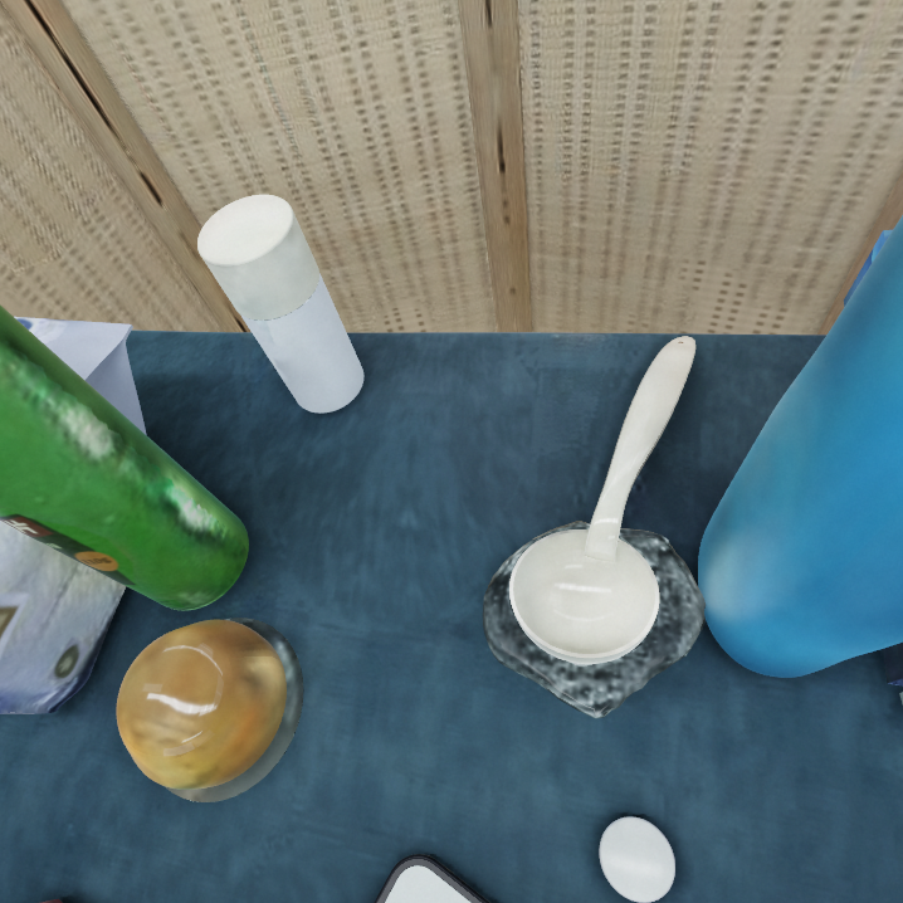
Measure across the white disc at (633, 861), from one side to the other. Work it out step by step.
Physical size: about 2.9 cm
Opposite edges: (607, 879), (666, 840)
Apparent size = sqrt((666 - 607)^2 + (879 - 840)^2) = 71 px
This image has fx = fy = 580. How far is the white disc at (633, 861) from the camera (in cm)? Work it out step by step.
Depth = focal length * physical size / apparent size = 580 * 2.9 / 71 = 23.7 cm
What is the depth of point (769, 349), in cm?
35.2
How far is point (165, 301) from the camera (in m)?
0.904
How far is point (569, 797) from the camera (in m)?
0.261
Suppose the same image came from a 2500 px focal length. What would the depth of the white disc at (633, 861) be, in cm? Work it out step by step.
Depth = focal length * physical size / apparent size = 2500 * 2.9 / 71 = 102.1 cm
